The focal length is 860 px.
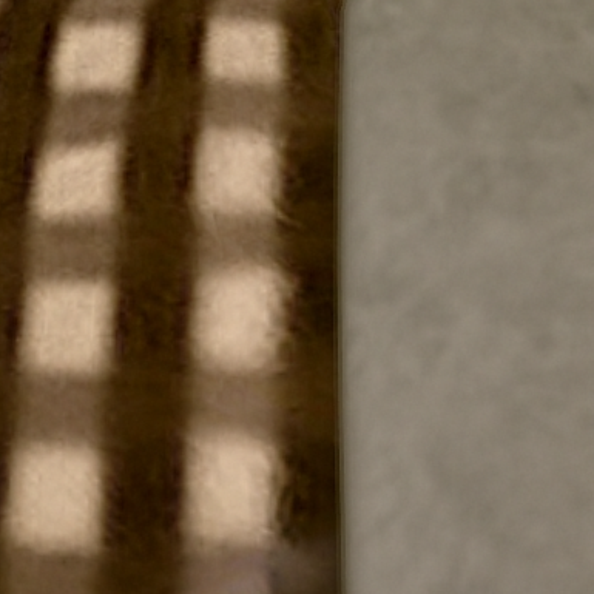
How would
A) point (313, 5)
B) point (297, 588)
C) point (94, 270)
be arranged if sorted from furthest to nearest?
1. point (313, 5)
2. point (94, 270)
3. point (297, 588)

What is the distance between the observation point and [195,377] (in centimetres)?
15.0

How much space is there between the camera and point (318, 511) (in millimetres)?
139

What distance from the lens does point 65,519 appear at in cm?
14.4

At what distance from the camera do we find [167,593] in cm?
13.8

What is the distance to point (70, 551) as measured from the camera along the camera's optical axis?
142mm

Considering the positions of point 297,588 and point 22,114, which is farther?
point 22,114

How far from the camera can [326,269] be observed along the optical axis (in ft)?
0.508

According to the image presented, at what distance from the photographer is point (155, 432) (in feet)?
0.483

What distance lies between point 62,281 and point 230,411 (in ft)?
0.131

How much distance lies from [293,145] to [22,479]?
0.078 metres

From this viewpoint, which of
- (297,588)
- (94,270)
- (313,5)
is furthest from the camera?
(313,5)

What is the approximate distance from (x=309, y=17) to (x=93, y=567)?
0.376 ft

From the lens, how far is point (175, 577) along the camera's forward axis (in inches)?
5.46

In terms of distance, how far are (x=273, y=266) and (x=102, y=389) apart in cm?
3.7

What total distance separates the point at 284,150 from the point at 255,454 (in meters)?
0.059

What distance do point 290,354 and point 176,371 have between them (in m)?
0.020

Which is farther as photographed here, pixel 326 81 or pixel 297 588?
pixel 326 81

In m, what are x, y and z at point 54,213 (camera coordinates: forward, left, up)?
(0.165, 0.045, 0.015)

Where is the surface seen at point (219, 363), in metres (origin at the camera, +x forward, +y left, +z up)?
(0.150, 0.013, -0.012)

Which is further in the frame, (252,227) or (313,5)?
(313,5)

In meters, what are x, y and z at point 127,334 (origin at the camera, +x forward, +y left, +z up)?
(0.154, 0.030, -0.007)

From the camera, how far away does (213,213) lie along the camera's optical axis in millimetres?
162
